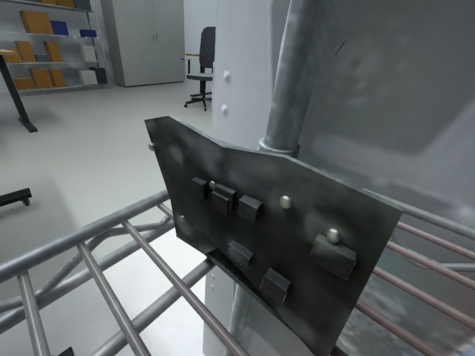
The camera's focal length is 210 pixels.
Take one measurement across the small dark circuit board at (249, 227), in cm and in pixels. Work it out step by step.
True size ≈ 6.3 cm
Edges: (165, 184), (364, 286)
Size in pixels = √((364 − 165)² + (286 − 184)²) = 224 px
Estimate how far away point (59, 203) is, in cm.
122.2
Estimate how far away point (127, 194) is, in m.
1.318
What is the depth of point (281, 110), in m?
0.145
